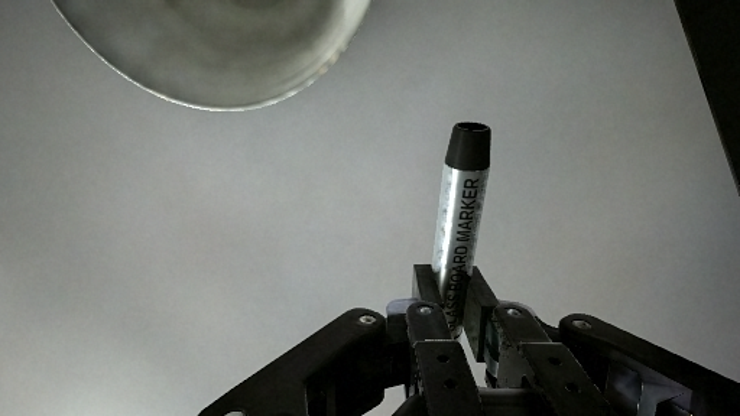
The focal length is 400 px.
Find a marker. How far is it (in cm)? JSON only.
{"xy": [458, 231], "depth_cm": 13.6}
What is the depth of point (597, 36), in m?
0.19
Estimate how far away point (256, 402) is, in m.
0.08
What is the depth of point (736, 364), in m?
0.28
